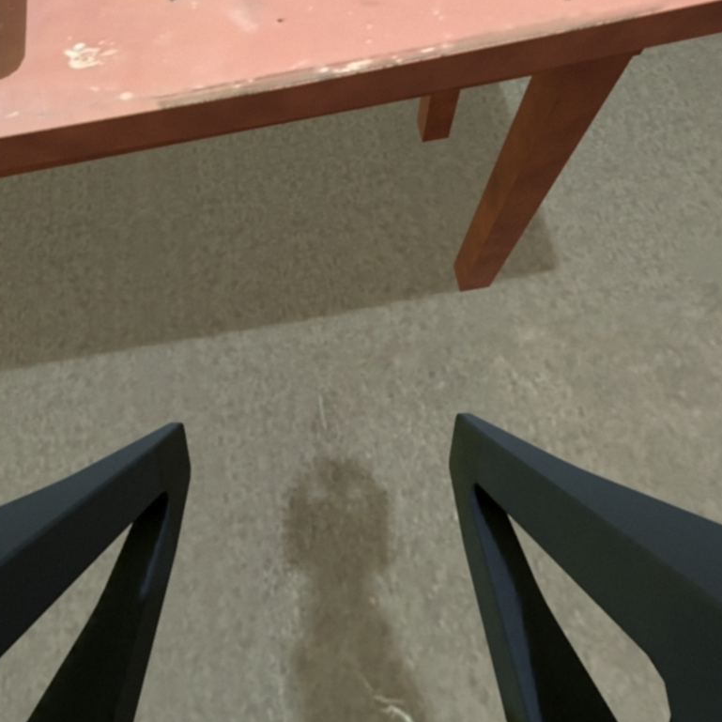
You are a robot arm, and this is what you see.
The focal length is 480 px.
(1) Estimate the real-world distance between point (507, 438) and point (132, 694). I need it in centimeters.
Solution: 7.3 centimetres
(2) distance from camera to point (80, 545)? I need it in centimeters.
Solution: 5.8 centimetres
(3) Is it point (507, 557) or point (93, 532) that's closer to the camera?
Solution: point (93, 532)
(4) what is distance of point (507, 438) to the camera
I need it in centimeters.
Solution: 8.1 centimetres
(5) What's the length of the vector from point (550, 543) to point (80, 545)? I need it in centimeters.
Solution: 5.9 centimetres
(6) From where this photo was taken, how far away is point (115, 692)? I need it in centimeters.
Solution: 7.0 centimetres
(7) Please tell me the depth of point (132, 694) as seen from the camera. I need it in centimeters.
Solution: 7.5 centimetres
